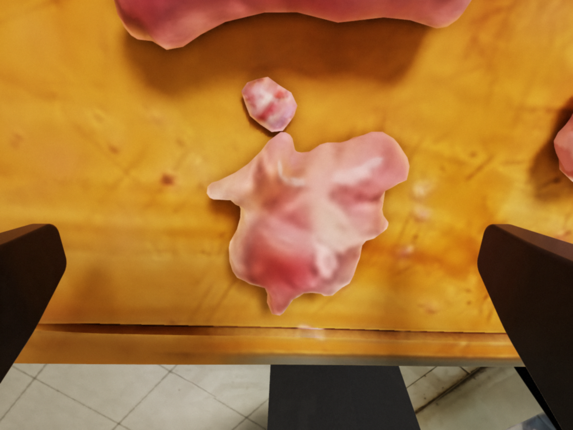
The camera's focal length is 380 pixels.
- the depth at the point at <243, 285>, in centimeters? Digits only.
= 12.0
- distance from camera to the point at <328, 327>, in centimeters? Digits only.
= 12.7
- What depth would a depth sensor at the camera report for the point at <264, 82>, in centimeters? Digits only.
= 9.1
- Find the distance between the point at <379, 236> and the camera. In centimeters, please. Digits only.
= 11.3
